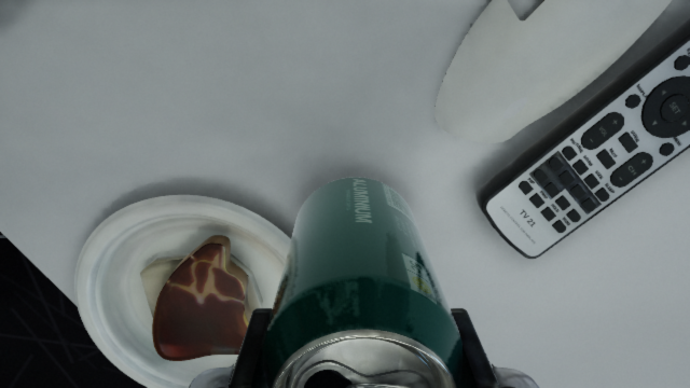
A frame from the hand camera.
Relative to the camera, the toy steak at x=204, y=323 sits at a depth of 25 centimetres.
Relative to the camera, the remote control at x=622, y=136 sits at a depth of 20 centimetres.
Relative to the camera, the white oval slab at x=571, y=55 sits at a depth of 21 centimetres.
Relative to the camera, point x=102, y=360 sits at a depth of 127 centimetres.
